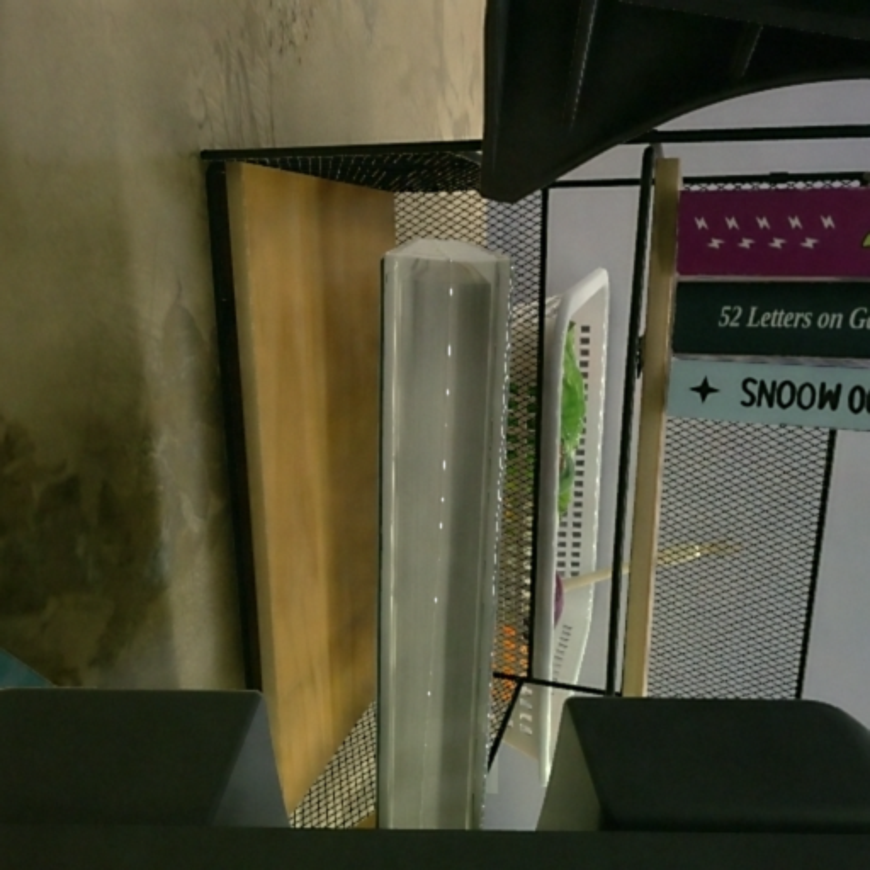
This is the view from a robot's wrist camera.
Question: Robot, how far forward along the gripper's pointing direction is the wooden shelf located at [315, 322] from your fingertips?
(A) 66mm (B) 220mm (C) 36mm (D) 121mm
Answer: (B)

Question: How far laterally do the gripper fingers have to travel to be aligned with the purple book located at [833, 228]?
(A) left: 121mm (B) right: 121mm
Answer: (B)

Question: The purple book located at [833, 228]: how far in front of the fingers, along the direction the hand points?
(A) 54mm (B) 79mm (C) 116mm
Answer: (C)

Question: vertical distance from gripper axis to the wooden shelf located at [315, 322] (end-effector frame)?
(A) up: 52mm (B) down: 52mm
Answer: (A)

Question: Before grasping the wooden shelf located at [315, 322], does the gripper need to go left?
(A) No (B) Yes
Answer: (B)

